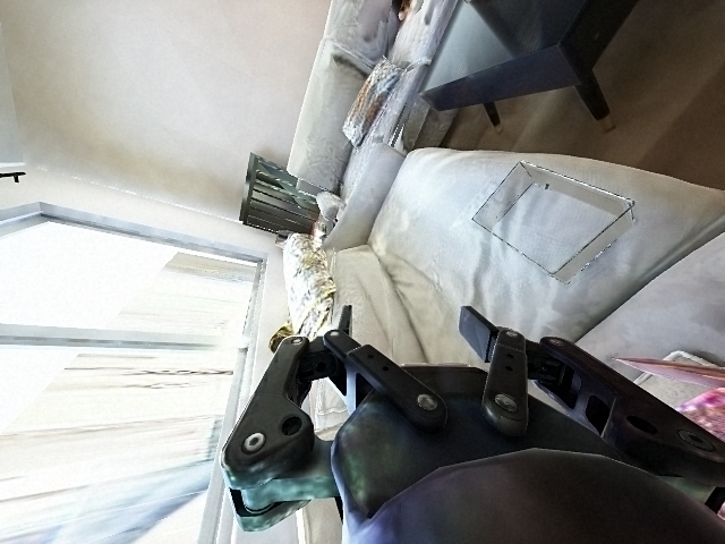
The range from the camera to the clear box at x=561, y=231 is 35.7 cm.
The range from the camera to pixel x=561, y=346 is 10.3 cm.
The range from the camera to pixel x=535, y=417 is 6.9 cm.
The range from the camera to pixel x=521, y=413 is 6.3 cm.
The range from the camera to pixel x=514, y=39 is 56.7 cm.
